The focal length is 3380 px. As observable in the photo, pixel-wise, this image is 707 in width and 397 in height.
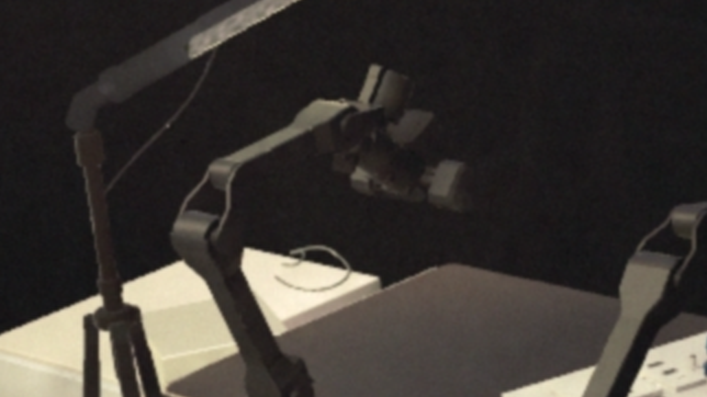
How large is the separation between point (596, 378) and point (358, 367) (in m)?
0.76

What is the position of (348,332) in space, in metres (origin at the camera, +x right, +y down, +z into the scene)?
(-0.008, 0.194, 4.887)

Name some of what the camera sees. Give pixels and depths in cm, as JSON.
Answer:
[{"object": "light stand", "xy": [216, 27], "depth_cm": 441.9}]

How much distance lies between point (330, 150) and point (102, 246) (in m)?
0.44

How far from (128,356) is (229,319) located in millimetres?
369

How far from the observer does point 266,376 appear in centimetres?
431.5

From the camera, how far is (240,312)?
13.997 ft

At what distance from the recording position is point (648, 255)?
4088mm

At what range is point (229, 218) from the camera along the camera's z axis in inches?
165.36

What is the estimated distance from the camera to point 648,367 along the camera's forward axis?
4568 millimetres

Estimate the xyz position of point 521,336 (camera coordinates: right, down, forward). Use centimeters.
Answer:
(23.8, 19.6, 478.5)

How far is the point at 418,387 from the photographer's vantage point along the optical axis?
464.2 cm

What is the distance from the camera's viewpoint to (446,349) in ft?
15.65

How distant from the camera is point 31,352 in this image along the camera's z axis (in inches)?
221.68
